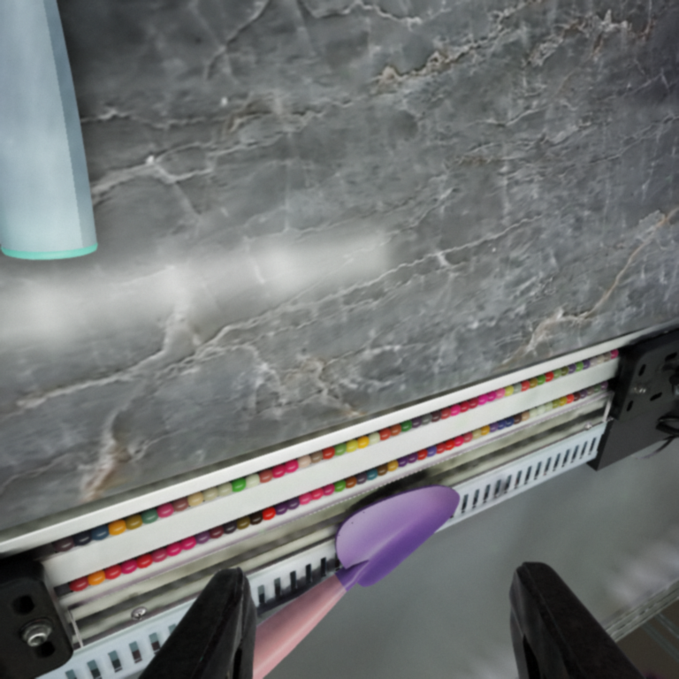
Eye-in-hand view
does the purple trowel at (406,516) fall within 20 cm of gripper tips
No.
The surface at (625,399) — how far ahead of the fingertips along the approach axis? (in cm)
29.1
How far must I translate sideways so my jaws align with the surface at (138,74)? (in cm) Positive means right.
-7.8
